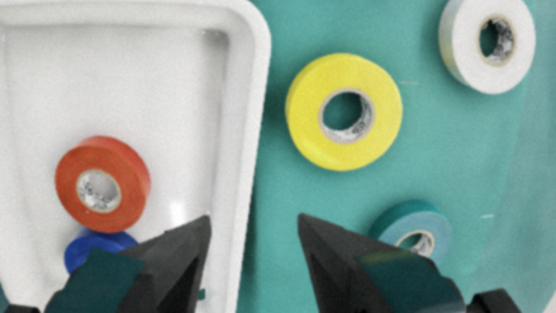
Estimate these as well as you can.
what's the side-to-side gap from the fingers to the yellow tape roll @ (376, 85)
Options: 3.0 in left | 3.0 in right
3.0 in right
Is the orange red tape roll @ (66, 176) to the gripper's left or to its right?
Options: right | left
left
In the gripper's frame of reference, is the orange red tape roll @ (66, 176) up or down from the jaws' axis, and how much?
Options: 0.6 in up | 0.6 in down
0.6 in down
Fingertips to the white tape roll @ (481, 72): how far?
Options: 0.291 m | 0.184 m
0.184 m
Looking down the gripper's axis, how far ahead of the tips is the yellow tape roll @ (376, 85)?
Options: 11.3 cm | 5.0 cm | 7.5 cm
7.5 cm
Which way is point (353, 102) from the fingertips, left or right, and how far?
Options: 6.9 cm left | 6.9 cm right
6.9 cm right
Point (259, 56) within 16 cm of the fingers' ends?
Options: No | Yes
Yes
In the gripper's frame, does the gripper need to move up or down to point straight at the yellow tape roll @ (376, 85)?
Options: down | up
up
